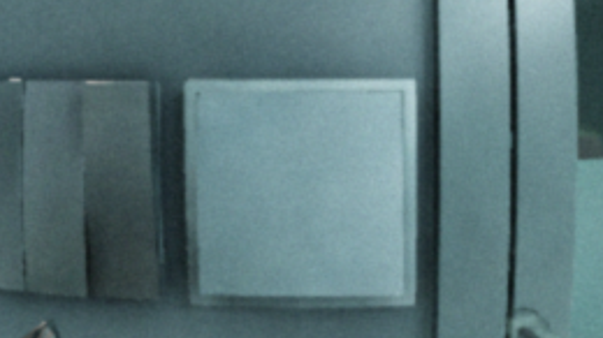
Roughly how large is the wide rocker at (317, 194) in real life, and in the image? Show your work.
Actual size ≈ 7.5 cm
Edge pixels: (197, 194), (403, 194)
Apparent size = 403 - 197 = 206 px
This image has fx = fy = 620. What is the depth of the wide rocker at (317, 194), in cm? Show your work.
Depth = focal length × actual size / apparent size = 620 × 7.5 / 206 = 22.6 cm
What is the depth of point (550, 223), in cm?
22.7
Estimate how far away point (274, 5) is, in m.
0.24
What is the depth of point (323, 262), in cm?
22.0
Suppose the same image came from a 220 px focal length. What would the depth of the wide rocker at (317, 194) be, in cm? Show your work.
Depth = focal length × actual size / apparent size = 220 × 7.5 / 206 = 8.0 cm
